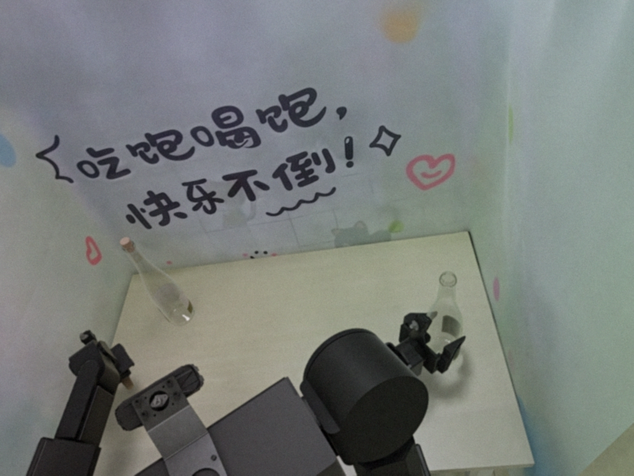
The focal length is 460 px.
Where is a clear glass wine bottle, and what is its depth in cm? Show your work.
Pixel: (179, 308)
Edges: (146, 291), (167, 275)
Size in the image = √((167 − 146)² + (291 − 275)²) = 26 px
Physical size ≈ 6.4 cm
Depth = focal length × physical size / size in the image = 460 × 6.4 / 26 = 113.2 cm
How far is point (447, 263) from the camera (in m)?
1.235
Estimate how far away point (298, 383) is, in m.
1.094
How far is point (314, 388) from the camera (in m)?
0.556
